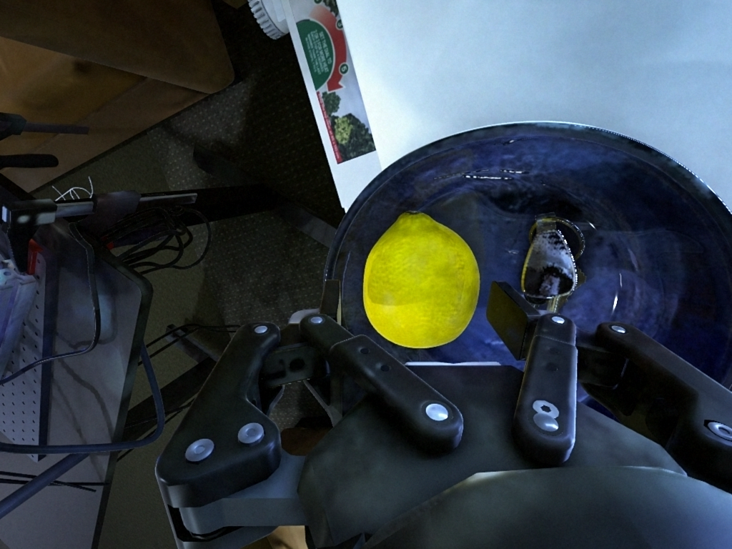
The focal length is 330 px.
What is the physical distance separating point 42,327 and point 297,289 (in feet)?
2.546

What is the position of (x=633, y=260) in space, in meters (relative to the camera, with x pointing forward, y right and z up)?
(0.167, 0.135, 0.007)

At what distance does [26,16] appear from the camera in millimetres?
547

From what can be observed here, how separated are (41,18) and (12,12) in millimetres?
37

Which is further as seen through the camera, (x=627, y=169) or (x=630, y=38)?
(x=630, y=38)

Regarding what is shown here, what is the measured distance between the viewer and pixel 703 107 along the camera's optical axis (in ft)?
0.536

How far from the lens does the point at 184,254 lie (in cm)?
137.7

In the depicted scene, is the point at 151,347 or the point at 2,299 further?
the point at 151,347

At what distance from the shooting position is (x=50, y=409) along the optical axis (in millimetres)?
551

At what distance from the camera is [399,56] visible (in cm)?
20.0

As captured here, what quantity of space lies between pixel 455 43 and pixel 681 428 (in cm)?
20.2

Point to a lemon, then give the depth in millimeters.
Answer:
[399, 287], 160 millimeters

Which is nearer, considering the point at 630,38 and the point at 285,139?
the point at 630,38

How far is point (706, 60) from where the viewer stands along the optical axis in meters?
0.158

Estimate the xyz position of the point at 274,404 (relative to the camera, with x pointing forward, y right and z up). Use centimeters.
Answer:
(11.4, -3.1, -4.5)

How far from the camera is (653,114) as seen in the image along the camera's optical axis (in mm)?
170

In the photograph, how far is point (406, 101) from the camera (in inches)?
8.12

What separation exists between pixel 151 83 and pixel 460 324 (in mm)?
1073
